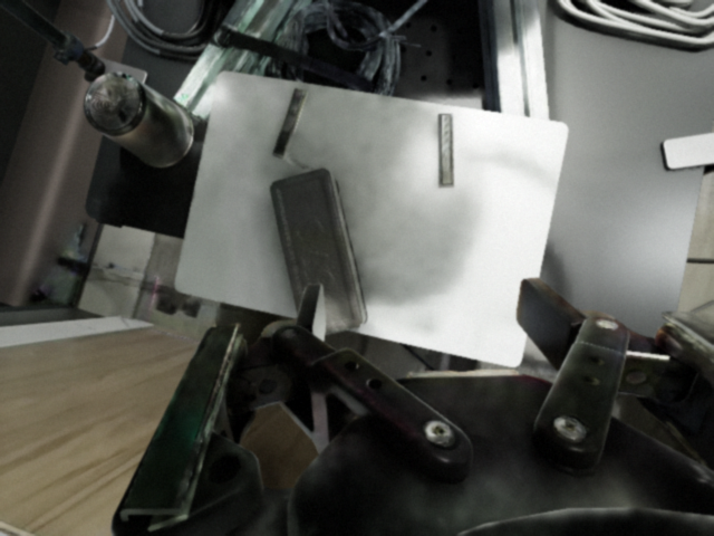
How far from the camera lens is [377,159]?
30.3 cm

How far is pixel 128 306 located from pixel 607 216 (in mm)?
1476

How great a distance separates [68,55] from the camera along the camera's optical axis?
350 mm

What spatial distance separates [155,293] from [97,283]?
0.23 m

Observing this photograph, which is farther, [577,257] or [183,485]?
[577,257]

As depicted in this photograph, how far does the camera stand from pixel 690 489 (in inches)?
2.57

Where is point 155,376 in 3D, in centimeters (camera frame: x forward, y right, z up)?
(86.6, -48.3, -26.1)

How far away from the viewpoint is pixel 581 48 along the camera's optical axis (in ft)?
1.15

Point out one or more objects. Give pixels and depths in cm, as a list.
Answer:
- small white board [409,181]: 30.0 cm
- white cable coil [607,17]: 34.1 cm
- grey rectangular block [314,209]: 27.9 cm
- metal cup [152,115]: 32.3 cm

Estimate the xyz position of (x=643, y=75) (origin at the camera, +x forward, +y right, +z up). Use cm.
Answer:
(34.5, 27.4, 18.4)

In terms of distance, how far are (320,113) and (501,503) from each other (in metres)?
0.31

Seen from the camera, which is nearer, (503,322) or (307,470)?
(307,470)

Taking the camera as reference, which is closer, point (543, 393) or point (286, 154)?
point (543, 393)

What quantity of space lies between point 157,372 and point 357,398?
3.219 feet

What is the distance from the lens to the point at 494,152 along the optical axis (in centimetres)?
29.4

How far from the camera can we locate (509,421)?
3.19 inches

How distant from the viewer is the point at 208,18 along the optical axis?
0.37 m

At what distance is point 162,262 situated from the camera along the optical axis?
1.33 meters
